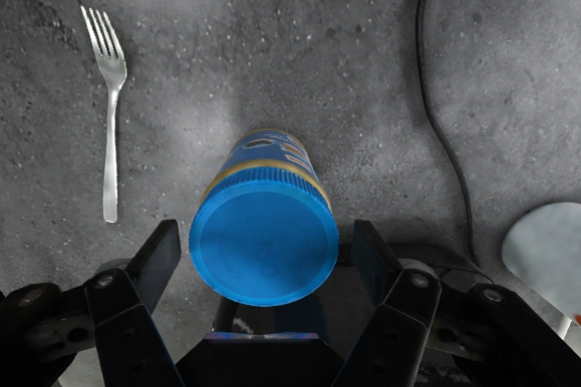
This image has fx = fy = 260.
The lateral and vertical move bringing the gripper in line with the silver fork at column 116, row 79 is 12.3cm to the left and 7.4cm up.
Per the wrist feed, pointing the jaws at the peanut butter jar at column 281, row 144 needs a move up.
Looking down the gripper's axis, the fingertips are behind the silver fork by 10.1cm.
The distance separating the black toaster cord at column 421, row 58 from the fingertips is 17.5cm.
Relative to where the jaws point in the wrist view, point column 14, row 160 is 0.3cm up.
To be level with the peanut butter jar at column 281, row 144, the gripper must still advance 4.5cm.
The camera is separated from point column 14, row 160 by 23.7cm.
